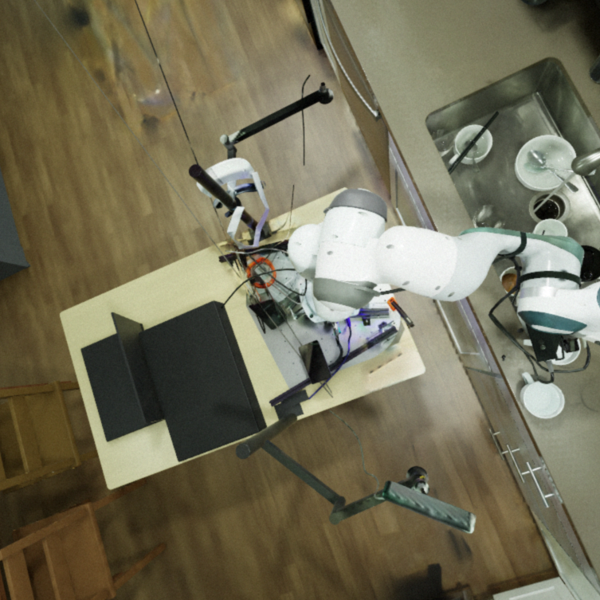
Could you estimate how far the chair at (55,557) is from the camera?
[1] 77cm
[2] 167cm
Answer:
2
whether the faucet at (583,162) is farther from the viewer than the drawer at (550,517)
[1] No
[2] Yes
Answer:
1
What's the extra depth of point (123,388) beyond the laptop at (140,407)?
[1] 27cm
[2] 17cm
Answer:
1
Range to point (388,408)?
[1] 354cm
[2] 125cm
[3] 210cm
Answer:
3
